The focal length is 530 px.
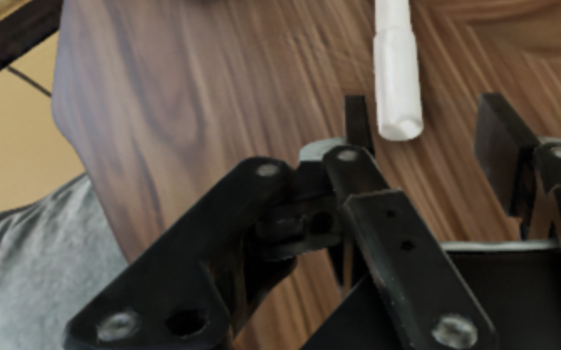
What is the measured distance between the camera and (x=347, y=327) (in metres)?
0.08

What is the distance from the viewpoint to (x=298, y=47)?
0.23 m

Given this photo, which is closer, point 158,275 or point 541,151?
point 158,275

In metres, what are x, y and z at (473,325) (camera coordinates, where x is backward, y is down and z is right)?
(-0.072, 0.020, 0.026)

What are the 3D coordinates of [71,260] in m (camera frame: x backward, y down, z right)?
(-0.725, 0.106, -0.265)

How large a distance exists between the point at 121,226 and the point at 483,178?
5.37 inches

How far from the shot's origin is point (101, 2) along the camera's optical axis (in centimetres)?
24.9

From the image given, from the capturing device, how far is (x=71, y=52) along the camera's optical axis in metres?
0.24

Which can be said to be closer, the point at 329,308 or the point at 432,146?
the point at 329,308

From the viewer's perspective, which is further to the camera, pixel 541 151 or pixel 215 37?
pixel 215 37

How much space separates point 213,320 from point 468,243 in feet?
0.16

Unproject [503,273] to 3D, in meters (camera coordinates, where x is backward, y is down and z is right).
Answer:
(-0.090, 0.017, 0.038)

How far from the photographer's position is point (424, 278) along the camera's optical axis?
0.08m

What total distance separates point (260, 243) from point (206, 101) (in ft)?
0.37

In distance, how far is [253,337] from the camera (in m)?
0.18

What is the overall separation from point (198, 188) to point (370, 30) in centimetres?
10.2

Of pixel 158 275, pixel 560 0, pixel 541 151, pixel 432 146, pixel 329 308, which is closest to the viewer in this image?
pixel 158 275

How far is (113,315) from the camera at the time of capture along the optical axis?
3.32 inches

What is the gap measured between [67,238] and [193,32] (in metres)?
0.58

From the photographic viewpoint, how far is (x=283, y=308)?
18.5 centimetres

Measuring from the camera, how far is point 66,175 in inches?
50.72

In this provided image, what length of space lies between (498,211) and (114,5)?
191mm

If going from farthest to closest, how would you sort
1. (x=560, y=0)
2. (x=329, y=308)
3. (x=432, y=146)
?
(x=560, y=0)
(x=432, y=146)
(x=329, y=308)
